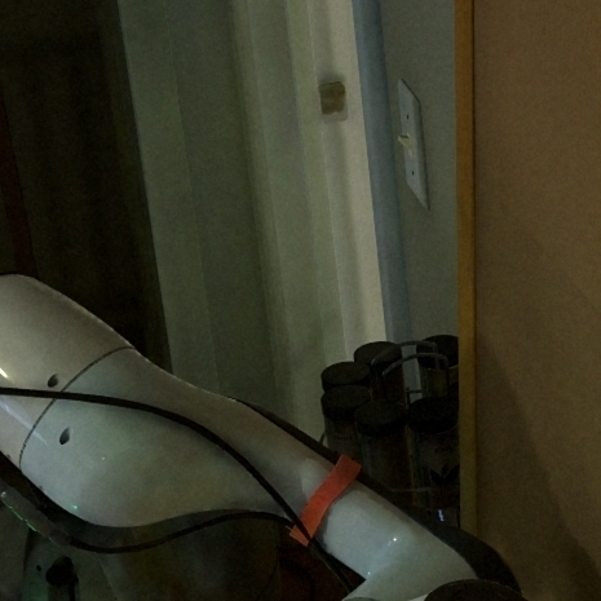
From where the camera is, is the surface at (283,367) the more distant one compared to the power cord at (312,595)? Write 1 for yes and 0 for no.

1

What is the depth value of the surface at (503,175) (m)? No need to be exact. Just the number.

1.6

Would you say the spice rack at (384,387) or the surface at (513,176) is farther from the camera?

spice rack at (384,387)

Any idea how far the surface at (275,450) is from the power cord at (312,595) (m)? No need to be exact. Just the number.

0.6

